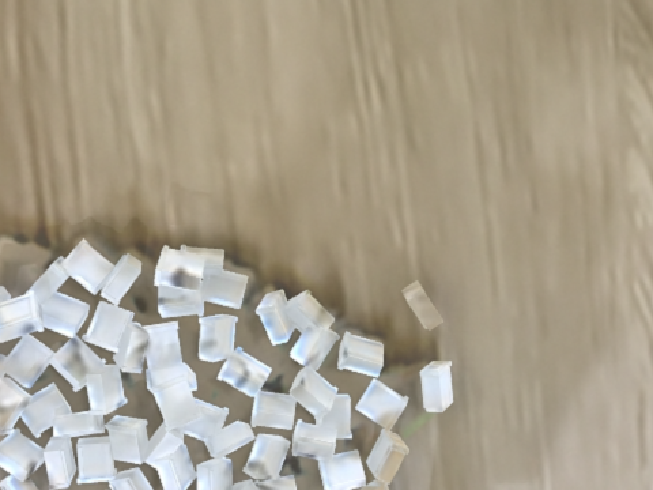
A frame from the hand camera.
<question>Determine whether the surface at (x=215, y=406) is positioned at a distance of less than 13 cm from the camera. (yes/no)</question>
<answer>no</answer>
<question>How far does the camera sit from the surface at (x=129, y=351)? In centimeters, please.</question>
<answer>about 18.3 cm</answer>
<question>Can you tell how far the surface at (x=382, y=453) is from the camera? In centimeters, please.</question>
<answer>about 19.1 cm</answer>
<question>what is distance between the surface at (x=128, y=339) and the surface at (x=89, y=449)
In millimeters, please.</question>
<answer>about 28 mm</answer>
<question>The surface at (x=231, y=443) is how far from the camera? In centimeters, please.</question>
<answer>about 18.7 cm</answer>
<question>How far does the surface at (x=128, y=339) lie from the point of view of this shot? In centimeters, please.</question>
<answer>about 18.3 cm</answer>
